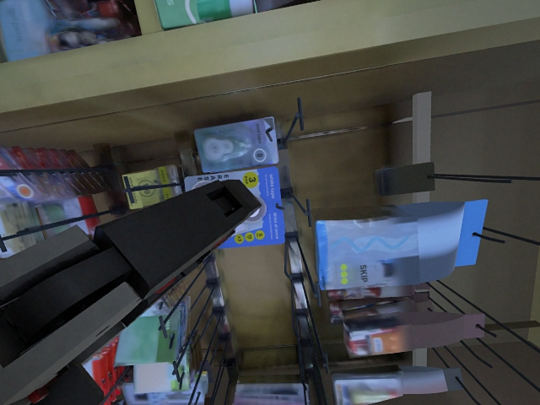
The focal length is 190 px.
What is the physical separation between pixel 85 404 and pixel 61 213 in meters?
0.524

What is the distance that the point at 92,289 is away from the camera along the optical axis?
0.079 metres

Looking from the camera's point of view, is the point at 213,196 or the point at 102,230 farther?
the point at 213,196

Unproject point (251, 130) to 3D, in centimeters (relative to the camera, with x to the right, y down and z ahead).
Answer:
(-3.6, -13.6, 36.3)

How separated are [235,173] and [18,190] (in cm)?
38.1

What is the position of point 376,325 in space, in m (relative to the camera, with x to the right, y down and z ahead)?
(0.187, 0.215, 0.337)

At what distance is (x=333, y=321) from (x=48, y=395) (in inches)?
20.46

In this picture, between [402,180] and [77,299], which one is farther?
[402,180]

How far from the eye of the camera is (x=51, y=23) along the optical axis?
10.19 inches

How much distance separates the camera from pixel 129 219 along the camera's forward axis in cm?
10.2

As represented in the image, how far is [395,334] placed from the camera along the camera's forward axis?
0.331 metres

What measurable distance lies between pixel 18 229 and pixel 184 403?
18.61 inches

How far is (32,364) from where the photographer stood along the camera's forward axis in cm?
6.3

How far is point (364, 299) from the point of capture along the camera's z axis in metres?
0.484

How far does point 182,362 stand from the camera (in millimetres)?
377

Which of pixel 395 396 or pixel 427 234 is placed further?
pixel 395 396

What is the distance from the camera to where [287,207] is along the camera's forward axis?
18.57 inches
